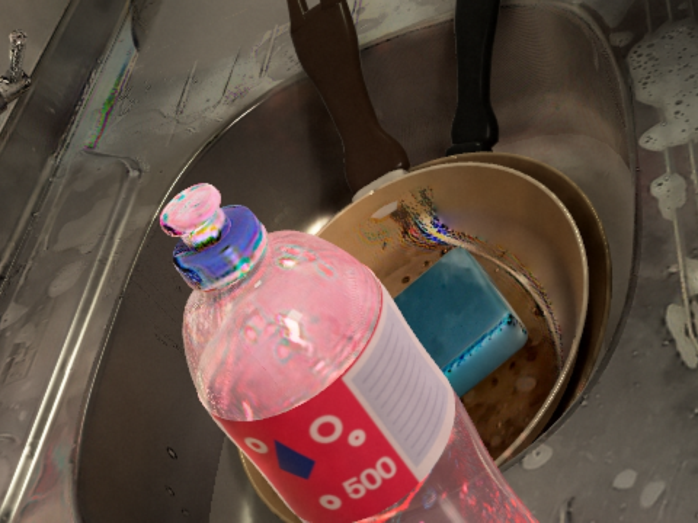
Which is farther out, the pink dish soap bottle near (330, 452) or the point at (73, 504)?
Between the pink dish soap bottle near (330, 452) and the point at (73, 504), the object deeper in the scene is the point at (73, 504).
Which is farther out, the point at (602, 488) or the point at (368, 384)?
Between the point at (602, 488) and the point at (368, 384), the object deeper in the scene is the point at (602, 488).
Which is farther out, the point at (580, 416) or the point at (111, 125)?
Between the point at (580, 416) and the point at (111, 125), the object deeper in the scene is the point at (111, 125).
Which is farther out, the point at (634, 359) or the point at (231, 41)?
Between the point at (634, 359) and the point at (231, 41), the object deeper in the scene is the point at (231, 41).
